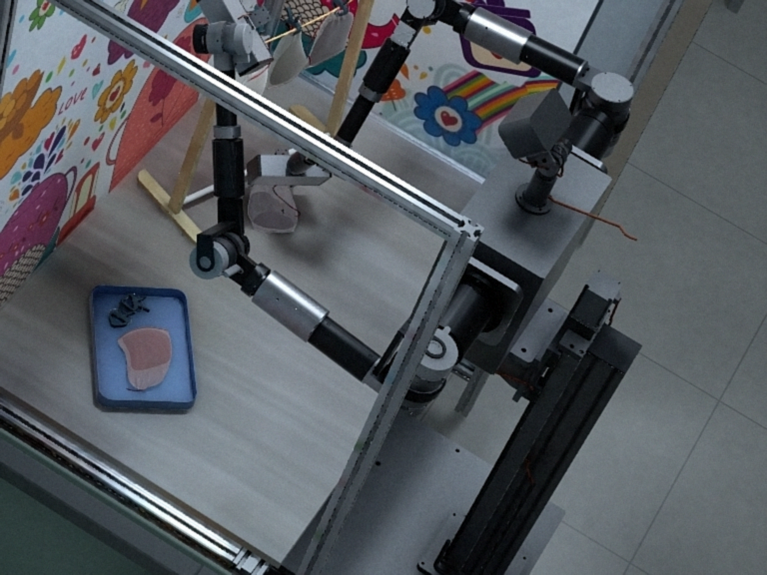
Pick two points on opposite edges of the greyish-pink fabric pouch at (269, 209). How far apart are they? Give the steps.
Physical size ≈ 10.2 cm
Edges: (247, 209), (296, 209)
Apparent size = 296 - 247 = 49 px
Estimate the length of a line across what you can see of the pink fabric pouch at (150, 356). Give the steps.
Physical size ≈ 8.8 cm
Edges: (126, 361), (171, 353)
Apparent size = √((171 - 126)² + (361 - 353)²) = 46 px
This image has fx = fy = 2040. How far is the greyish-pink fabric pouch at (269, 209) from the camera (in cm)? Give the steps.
Distance = focal length × physical size / apparent size = 2040 × 10.2 / 49 = 424.7 cm
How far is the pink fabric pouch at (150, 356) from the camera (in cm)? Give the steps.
Distance = focal length × physical size / apparent size = 2040 × 8.8 / 46 = 390.3 cm
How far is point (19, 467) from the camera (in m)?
2.42
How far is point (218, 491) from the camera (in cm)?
374.2
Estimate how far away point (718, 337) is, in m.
5.36
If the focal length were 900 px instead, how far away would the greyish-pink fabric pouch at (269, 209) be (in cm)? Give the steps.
Distance = focal length × physical size / apparent size = 900 × 10.2 / 49 = 187.3 cm
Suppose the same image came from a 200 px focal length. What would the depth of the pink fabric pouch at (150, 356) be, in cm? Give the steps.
Distance = focal length × physical size / apparent size = 200 × 8.8 / 46 = 38.3 cm
